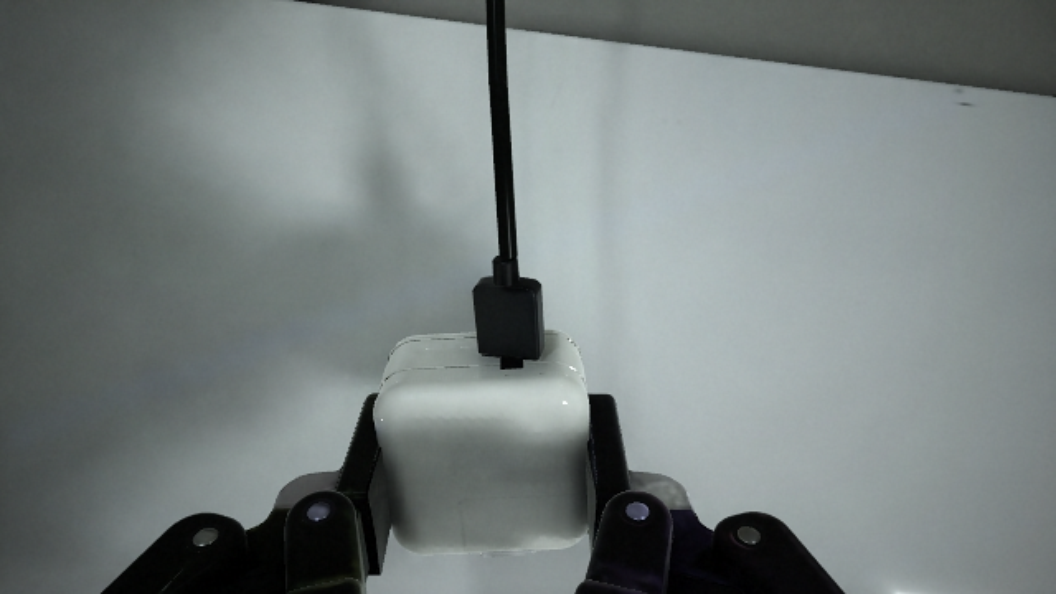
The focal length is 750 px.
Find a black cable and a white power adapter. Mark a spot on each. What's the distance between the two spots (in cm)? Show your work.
Black cable: pixel (500, 180), depth ≈ 14.7 cm
White power adapter: pixel (518, 424), depth ≈ 15.2 cm
Difference in the image plane ≈ 4.9 cm
Depth difference = 15.2 − 14.7 = 0.5 cm
Distance = √(difference in the image plane² + depth difference²) = √(4.9² + 0.5²) = 4.9 cm
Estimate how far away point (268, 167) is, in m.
0.237
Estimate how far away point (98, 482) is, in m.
0.238
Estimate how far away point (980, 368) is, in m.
0.229
